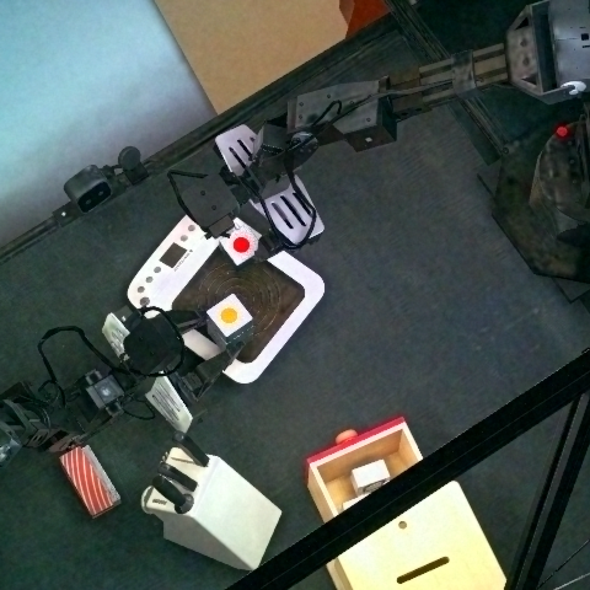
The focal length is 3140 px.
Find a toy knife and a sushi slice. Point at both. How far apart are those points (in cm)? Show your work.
Toy knife: at (202, 461), depth ≈ 328.3 cm
Sushi slice: at (234, 323), depth ≈ 337.9 cm
Gap across the image ≈ 14.6 cm
Depth gap = 337.9 - 328.3 = 9.6 cm
Straight-line distance = √(gap across the image² + depth gap²) = √(14.6² + 9.6²) = 17.5 cm
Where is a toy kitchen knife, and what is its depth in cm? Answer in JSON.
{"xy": [191, 484], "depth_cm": 327.4}
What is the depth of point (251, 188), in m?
3.27
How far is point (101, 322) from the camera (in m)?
3.48
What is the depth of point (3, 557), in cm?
338.2
